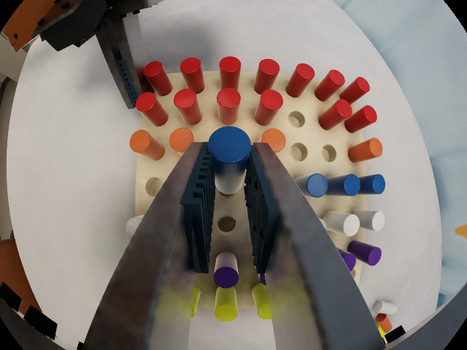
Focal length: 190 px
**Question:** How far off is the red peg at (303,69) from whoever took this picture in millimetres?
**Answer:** 110 millimetres

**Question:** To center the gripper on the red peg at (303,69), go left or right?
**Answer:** right

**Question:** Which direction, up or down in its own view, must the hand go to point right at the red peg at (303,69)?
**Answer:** up

